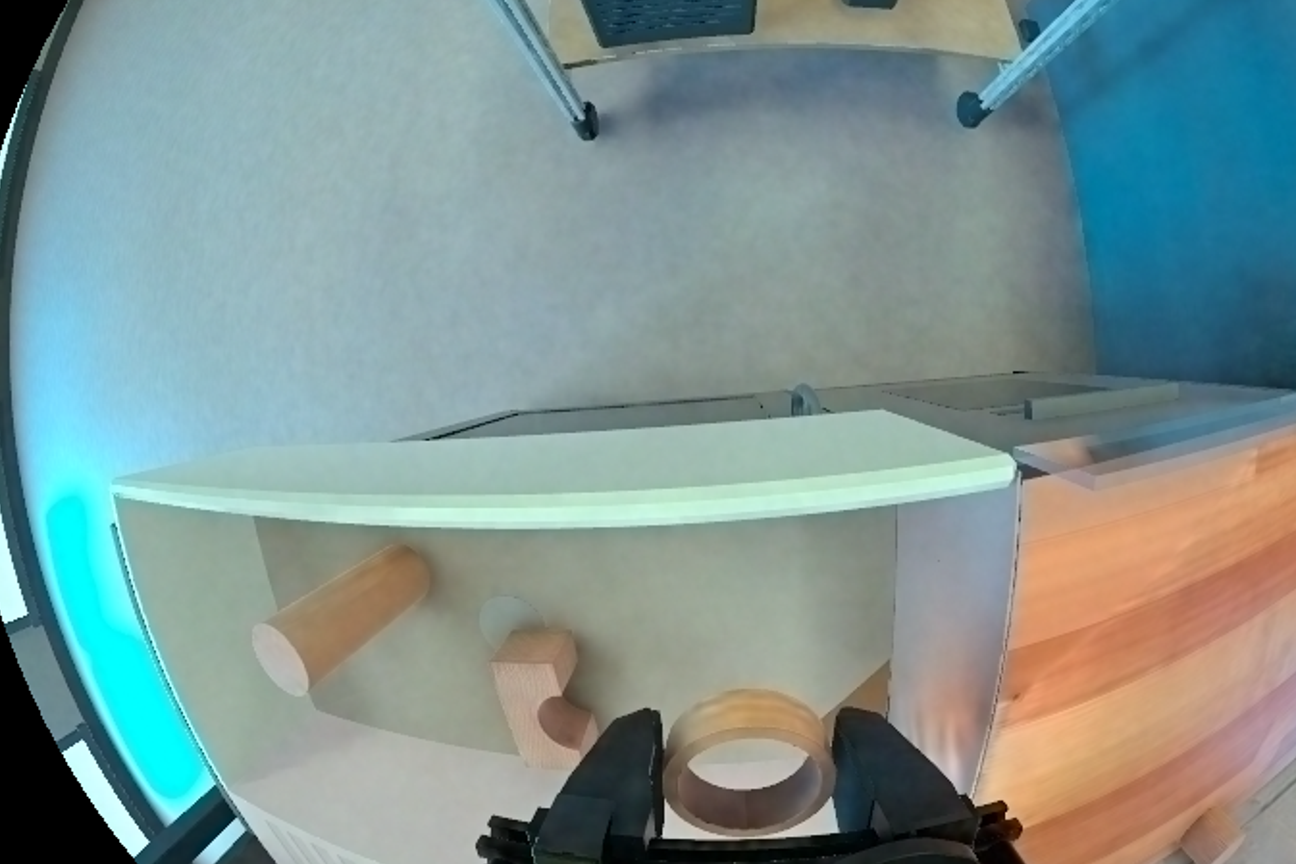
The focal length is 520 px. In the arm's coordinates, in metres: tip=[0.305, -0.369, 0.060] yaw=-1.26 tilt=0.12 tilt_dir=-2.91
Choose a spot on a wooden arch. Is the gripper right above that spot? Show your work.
Wooden arch: pixel (518, 664)
Going straight down, the gripper lands at: (737, 591)
Error right in the picture ≈ -0.086 m
Error up in the picture ≈ -0.025 m
Picture right, in the arm's axes = (cos(yaw), sin(yaw)) = (cos(-1.26), sin(-1.26)) = (0.306, -0.952)
Picture up, in the arm's axes = (-sin(yaw), cos(yaw)) = (0.952, 0.306)
Move = error right × picture right + error up × picture up = -0.086 × (0.306, -0.952) + (-0.025) × (0.952, 0.306) = (-0.050, 0.074) m
Goal = tip + move = (0.305, -0.369) + (-0.050, 0.074) = (0.255, -0.295) m
Distance to move = √((-0.050)² + 0.074²) = 0.089 m
Lined up (within 0.02 m)? 0.089 ≥ 0.02, so no
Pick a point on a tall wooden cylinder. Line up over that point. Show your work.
Tall wooden cylinder: pixel (395, 580)
Going straight down, the gripper lands at: (737, 591)
Error right in the picture ≈ -0.141 m
Error up in the picture ≈ 0.004 m
Picture right, in the arm's axes = (cos(yaw), sin(yaw)) = (cos(-1.26), sin(-1.26)) = (0.306, -0.952)
Picture up, in the arm's axes = (-sin(yaw), cos(yaw)) = (0.952, 0.306)
Move = error right × picture right + error up × picture up = -0.141 × (0.306, -0.952) + 0.004 × (0.952, 0.306) = (-0.039, 0.135) m
Goal = tip + move = (0.305, -0.369) + (-0.039, 0.135) = (0.266, -0.234) m
Distance to move = √((-0.039)² + 0.135²) = 0.141 m
Lined up to begin with (within 0.02 m)? 0.141 ≥ 0.02, so no
